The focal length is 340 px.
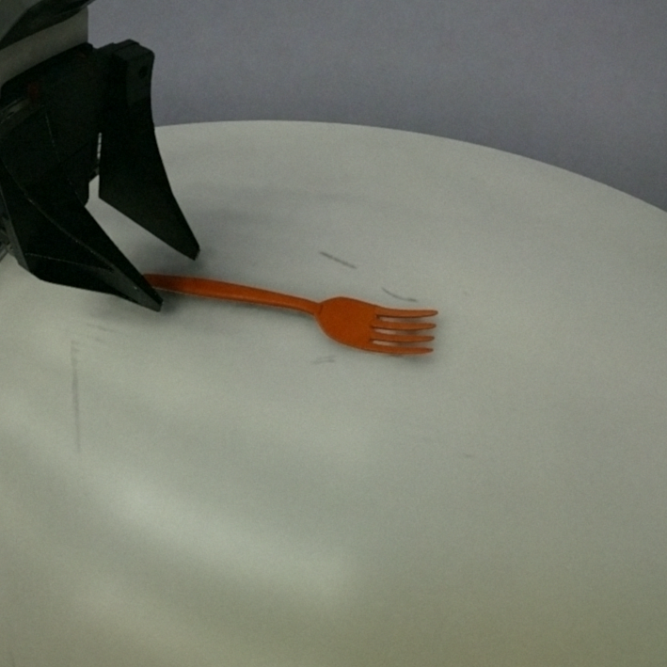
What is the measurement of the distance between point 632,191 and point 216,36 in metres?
0.51

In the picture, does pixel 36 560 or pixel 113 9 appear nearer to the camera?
pixel 36 560

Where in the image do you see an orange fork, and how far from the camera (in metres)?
(332,315), 0.164 metres

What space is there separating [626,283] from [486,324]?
133 millimetres

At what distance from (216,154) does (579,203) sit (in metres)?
0.33

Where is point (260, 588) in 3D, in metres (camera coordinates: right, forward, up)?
(-0.027, 0.103, -0.096)

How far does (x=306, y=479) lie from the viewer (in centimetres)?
12.7

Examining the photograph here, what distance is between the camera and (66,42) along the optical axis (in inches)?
2.89

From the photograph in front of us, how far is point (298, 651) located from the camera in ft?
0.29

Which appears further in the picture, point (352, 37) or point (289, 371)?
point (352, 37)

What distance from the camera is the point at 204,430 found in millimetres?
139

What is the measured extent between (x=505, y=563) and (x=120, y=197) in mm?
262

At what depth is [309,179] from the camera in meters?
0.24

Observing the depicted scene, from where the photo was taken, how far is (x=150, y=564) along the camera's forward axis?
0.10 metres

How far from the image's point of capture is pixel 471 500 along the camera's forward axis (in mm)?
119

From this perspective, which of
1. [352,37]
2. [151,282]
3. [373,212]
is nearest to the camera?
[151,282]

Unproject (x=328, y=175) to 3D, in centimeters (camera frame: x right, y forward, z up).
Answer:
(-0.3, 24.5, 12.1)

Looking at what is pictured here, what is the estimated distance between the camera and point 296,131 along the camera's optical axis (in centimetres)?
29.8
